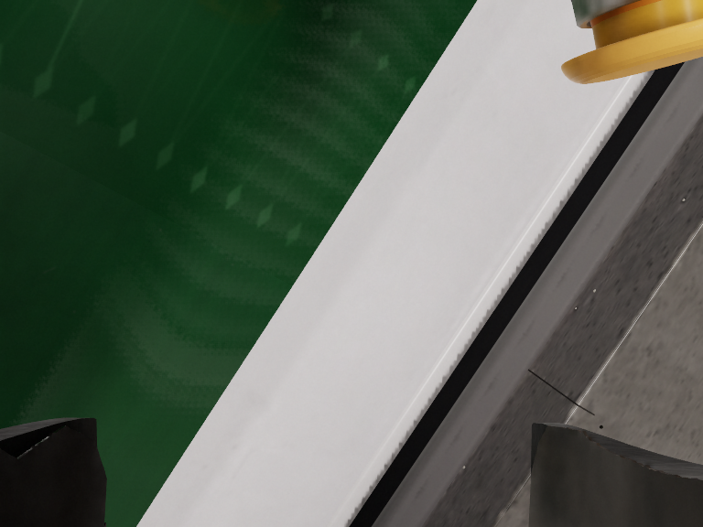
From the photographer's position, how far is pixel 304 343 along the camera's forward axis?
365mm

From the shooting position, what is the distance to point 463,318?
416 mm

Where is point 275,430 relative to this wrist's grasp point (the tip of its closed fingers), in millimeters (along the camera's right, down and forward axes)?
(-38, 61, 276)

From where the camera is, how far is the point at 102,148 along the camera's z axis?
0.21 metres

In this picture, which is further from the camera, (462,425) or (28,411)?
(462,425)

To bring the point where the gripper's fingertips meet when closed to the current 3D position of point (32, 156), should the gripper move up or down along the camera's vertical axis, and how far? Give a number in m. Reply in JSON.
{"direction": "up", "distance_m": 0.067}

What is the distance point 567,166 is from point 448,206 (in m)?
0.09

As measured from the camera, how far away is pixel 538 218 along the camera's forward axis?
1.354 feet

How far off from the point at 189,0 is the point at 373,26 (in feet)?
0.22

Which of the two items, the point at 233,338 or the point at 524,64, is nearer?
the point at 233,338

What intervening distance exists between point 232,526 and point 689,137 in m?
0.34

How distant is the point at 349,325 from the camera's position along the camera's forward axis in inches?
14.76

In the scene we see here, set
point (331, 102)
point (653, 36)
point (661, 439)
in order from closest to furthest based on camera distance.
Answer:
point (653, 36) → point (331, 102) → point (661, 439)

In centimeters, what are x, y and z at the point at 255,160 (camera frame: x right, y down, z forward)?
(-3.5, -3.7, 24.0)

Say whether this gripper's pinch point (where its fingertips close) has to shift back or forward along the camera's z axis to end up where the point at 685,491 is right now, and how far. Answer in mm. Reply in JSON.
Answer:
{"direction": "back", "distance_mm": 50}

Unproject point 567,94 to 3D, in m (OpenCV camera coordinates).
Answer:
(0.127, -0.099, 0.390)

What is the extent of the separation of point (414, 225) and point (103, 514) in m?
0.29

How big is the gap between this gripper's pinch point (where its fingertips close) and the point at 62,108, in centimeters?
15.6

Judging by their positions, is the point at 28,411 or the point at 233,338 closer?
the point at 28,411

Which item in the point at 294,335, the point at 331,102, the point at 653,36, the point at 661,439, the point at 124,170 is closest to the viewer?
the point at 653,36

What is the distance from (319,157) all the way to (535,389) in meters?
0.19

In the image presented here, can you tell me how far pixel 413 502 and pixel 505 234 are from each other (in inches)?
7.03

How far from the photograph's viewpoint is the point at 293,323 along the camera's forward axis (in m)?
0.36

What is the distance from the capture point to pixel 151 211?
9.01 inches

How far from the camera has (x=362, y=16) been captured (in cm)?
23.9

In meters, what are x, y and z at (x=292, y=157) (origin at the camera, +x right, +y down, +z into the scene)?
(-0.022, -0.039, 0.246)

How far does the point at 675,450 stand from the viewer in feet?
1.34
